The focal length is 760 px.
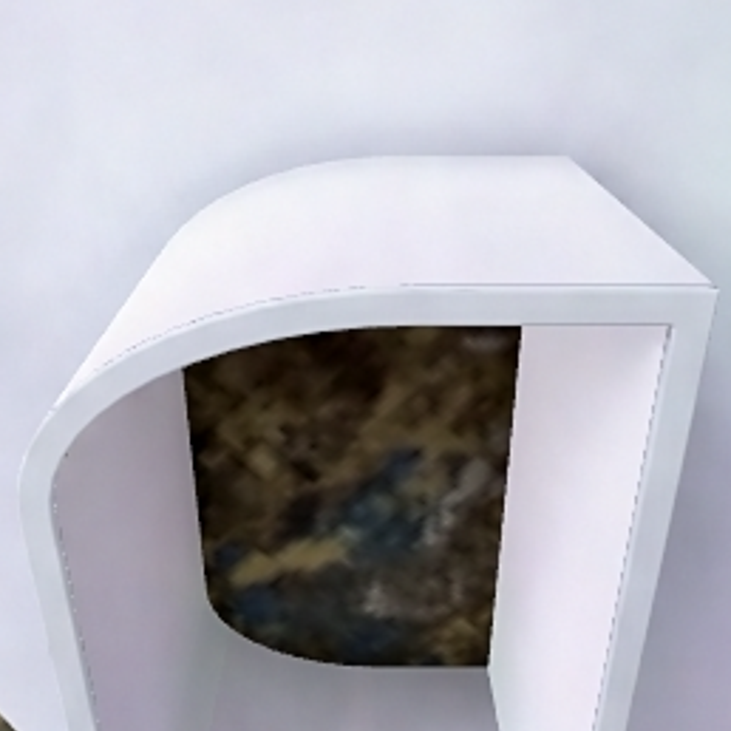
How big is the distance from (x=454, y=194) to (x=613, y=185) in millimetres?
29

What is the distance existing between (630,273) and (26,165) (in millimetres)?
75

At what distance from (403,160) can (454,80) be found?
0.011m

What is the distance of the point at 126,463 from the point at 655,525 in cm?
5.5

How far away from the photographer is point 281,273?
0.200ft

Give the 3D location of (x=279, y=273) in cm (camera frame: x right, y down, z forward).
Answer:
(-0.7, -0.8, 6.1)

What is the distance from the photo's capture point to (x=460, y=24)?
8.7 centimetres

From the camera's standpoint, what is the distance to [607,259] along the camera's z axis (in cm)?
6.1

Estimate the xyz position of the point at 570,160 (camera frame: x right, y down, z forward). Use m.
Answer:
(0.025, -0.026, 0.093)

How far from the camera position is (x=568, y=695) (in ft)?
0.287

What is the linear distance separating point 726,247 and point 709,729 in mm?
94

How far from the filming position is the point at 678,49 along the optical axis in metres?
0.089

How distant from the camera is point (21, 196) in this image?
0.314ft

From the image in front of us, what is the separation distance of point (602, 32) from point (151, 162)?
0.186 ft

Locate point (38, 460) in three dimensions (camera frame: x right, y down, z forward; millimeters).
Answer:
(-27, 7, 62)

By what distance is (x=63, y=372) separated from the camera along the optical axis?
0.354ft

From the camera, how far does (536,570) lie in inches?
4.01

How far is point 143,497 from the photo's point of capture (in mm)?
92
